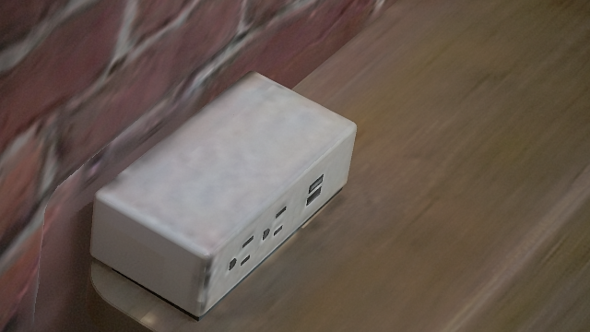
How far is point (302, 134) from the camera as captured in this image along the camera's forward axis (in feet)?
3.38

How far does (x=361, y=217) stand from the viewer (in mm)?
1059

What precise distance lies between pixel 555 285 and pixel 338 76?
0.640 ft

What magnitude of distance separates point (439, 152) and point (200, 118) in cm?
15.5

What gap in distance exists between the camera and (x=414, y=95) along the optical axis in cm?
114.6

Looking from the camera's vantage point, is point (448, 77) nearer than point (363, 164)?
No

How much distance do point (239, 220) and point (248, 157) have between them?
0.05 m

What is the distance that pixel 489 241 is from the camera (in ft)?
3.48

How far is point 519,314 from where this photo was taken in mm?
1019

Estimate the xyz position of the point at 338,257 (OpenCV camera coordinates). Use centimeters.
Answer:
(2.3, 4.8, 103.2)

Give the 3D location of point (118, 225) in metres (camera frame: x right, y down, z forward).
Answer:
(-0.088, 0.030, 0.976)

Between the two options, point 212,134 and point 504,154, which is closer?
point 212,134

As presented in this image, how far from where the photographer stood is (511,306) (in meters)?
1.02

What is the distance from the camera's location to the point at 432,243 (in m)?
1.05

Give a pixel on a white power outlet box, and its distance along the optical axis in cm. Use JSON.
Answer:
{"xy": [214, 217], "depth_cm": 97.2}

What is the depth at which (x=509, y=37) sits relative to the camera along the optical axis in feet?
3.95

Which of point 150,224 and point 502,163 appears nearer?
point 150,224

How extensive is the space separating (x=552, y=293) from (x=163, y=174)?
0.712ft
